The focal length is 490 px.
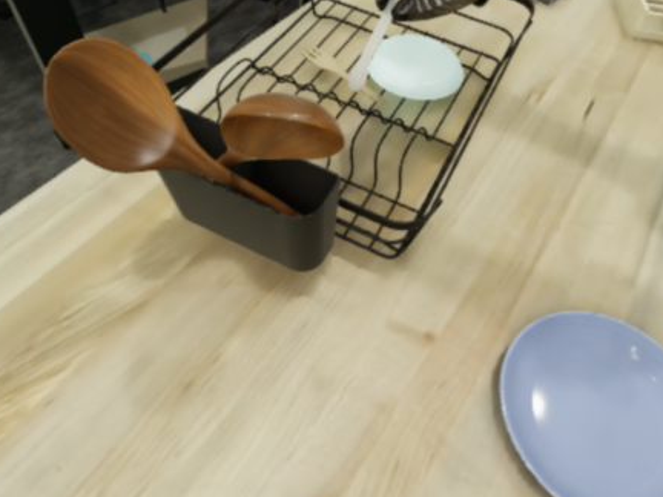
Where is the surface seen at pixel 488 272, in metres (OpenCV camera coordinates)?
(0.154, 0.023, 0.477)

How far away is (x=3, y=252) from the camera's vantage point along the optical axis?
1.501 feet

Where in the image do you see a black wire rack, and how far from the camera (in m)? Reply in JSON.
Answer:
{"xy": [421, 221], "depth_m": 0.386}

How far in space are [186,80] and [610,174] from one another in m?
1.605

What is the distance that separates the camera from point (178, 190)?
1.308 feet

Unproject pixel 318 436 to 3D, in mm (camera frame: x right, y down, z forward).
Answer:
(-10, 145, 384)

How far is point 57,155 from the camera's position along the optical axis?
1.644 meters

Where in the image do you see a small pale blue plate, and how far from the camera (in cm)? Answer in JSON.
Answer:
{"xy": [427, 62], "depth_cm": 59.9}

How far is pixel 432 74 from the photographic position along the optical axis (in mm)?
584

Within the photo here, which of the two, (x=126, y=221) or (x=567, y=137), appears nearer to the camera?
(x=126, y=221)

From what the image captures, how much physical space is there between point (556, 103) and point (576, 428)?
1.374ft

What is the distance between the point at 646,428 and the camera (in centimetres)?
39.7

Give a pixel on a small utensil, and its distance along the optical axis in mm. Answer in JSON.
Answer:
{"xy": [361, 68], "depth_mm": 356}

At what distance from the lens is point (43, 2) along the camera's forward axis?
4.290 ft

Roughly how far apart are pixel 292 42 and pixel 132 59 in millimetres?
403

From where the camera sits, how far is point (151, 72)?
310 mm

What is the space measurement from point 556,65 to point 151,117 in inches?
22.96

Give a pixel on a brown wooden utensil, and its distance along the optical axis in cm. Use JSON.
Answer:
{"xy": [264, 121], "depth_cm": 29.5}

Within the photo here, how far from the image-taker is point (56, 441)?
37.2 centimetres

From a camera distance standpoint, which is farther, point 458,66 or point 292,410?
point 458,66

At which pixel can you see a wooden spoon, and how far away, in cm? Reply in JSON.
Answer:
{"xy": [146, 125], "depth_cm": 31.7}

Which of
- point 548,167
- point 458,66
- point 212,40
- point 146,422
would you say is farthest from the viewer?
point 212,40
